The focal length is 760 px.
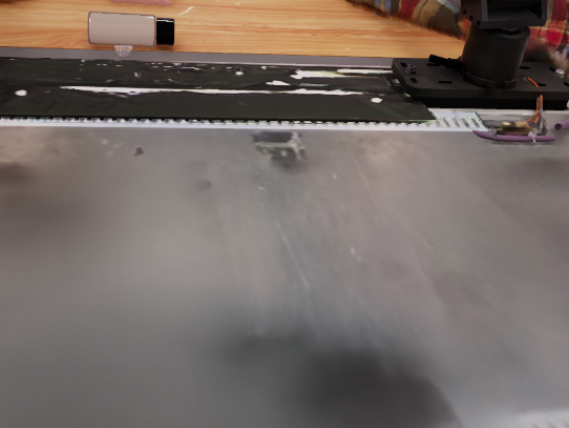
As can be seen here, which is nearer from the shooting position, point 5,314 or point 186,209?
point 5,314

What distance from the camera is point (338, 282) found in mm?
557

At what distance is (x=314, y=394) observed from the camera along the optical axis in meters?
0.473

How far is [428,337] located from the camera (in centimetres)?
52.4

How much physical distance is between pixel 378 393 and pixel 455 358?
0.066 meters

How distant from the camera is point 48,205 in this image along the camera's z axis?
0.586m

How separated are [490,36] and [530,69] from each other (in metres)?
0.107

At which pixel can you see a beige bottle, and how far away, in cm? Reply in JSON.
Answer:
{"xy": [127, 38], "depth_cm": 79.9}

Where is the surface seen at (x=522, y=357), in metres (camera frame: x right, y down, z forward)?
(0.163, 0.098, 0.519)

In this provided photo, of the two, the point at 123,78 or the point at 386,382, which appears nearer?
the point at 386,382

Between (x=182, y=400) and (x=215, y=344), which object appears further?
(x=215, y=344)

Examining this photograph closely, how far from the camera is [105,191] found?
1.995 ft

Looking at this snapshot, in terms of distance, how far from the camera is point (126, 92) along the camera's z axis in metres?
0.732

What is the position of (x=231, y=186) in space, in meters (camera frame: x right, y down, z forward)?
(-0.044, -0.023, 0.634)

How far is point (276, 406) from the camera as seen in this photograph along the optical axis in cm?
46.3

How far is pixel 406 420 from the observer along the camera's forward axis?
46.6cm

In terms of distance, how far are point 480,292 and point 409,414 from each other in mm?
135

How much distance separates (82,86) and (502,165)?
0.410 meters
